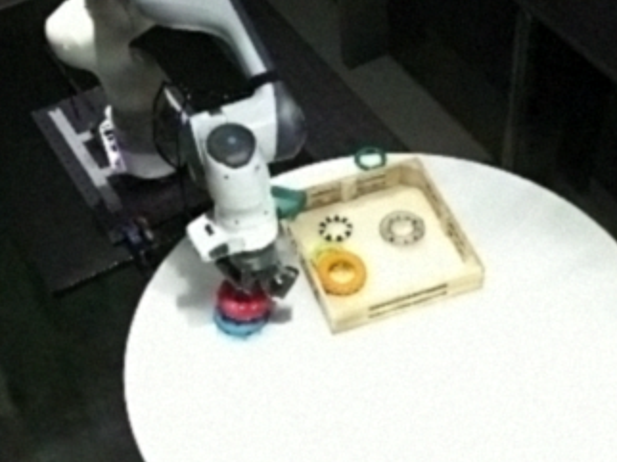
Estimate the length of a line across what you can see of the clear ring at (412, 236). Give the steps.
Real size ≈ 8.2 cm
Edge pixels: (379, 229), (425, 229)
Apparent size = 425 - 379 = 46 px
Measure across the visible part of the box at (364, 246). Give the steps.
Real size ≈ 28.9 cm
Edge pixels: (300, 267), (455, 218)
Apparent size = √((455 - 300)² + (267 - 218)²) = 163 px
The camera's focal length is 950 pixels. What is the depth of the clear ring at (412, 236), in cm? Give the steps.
Depth = focal length · real size / apparent size = 950 · 8.2 / 46 = 169.3 cm
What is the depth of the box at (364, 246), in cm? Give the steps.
Depth = focal length · real size / apparent size = 950 · 28.9 / 163 = 168.4 cm
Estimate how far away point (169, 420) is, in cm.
151.0
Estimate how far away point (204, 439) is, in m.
1.490
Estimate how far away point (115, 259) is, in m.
1.851
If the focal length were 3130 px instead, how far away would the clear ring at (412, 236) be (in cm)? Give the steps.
Depth = focal length · real size / apparent size = 3130 · 8.2 / 46 = 558.0 cm
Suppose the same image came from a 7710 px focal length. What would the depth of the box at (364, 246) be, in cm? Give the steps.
Depth = focal length · real size / apparent size = 7710 · 28.9 / 163 = 1367.0 cm
